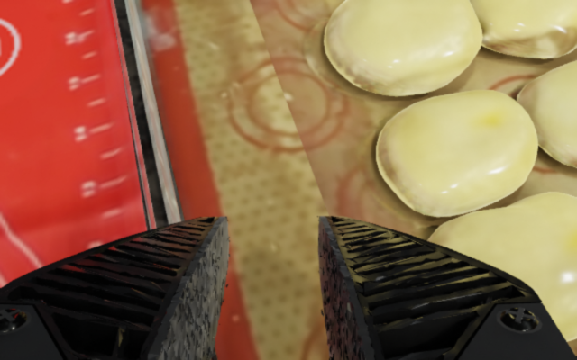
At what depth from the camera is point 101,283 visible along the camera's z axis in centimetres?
9.5

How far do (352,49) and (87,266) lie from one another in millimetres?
165

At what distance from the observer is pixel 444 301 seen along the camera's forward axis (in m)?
0.088

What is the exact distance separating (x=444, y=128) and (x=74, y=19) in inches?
6.47

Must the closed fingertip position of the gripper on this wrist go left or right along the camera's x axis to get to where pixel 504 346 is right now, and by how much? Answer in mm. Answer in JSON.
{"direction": "right", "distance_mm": 30}

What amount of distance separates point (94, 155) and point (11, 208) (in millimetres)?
34

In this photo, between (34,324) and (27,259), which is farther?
(27,259)

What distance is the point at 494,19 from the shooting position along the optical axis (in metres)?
0.253

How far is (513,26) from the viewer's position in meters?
0.251

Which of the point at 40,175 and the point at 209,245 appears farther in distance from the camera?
the point at 40,175

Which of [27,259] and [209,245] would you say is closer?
[209,245]

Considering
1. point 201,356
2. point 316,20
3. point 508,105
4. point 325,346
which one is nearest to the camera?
point 201,356

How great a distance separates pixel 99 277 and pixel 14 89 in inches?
7.37

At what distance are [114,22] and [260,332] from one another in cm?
14.1

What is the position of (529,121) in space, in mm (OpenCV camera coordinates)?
(85, -21, 224)

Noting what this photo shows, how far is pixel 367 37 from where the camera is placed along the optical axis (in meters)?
0.240

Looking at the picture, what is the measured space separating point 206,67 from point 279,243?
0.085 meters

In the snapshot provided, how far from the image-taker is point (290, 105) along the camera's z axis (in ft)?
0.822

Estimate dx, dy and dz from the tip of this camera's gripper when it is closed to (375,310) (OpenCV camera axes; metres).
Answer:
(0.015, 0.005, -0.052)

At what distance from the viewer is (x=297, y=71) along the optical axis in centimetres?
25.9

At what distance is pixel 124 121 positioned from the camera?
0.778 ft

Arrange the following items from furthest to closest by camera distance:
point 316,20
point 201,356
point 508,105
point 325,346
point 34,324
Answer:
point 316,20, point 508,105, point 325,346, point 201,356, point 34,324

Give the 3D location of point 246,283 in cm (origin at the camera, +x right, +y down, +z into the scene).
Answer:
(-1.4, 3.4, 21.1)

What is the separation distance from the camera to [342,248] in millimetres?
107

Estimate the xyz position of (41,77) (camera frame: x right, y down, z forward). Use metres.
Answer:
(-0.100, -0.042, 0.258)

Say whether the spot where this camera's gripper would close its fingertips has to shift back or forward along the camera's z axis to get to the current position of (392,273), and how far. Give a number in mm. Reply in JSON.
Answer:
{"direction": "back", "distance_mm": 40}

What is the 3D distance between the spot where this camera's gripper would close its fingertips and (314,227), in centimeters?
8.6
